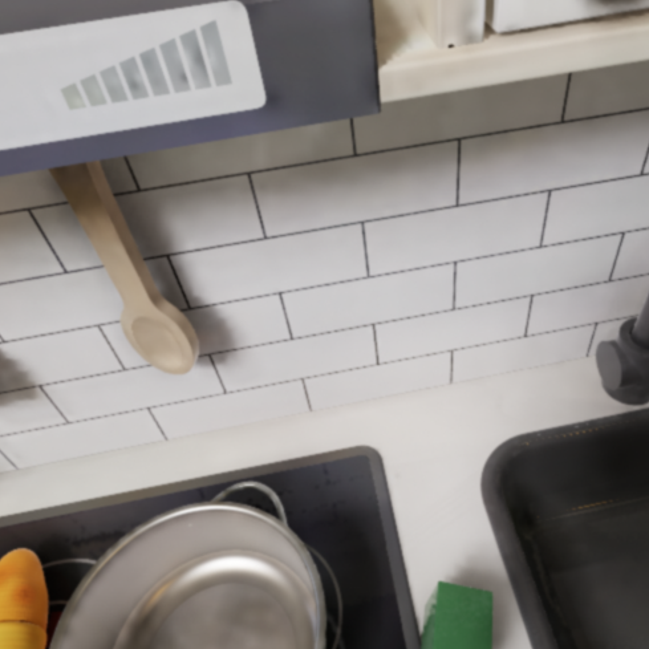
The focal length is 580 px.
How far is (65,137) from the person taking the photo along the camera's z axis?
13.9 cm

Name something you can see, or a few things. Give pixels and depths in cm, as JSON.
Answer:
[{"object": "wooden spoon", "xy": [169, 332], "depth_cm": 29.5}]

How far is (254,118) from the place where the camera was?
140 mm

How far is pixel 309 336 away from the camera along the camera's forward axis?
0.346 metres

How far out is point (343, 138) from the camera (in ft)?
0.852

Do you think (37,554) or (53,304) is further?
(37,554)

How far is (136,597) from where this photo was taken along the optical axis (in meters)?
0.310

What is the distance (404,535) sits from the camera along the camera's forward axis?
32.7 centimetres

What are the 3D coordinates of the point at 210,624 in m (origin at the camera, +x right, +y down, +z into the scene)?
(-0.059, 0.157, 0.306)

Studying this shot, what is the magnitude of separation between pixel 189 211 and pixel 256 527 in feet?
0.527

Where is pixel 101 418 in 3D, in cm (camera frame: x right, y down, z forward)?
(-13.8, 5.9, 37.5)

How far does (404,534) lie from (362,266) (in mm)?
154

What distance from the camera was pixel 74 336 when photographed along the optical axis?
32.5cm

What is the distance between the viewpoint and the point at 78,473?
0.391 m

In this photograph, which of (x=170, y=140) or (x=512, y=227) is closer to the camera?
(x=170, y=140)

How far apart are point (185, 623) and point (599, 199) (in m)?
0.312

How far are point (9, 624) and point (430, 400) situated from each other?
0.261 m

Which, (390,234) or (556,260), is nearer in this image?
(390,234)
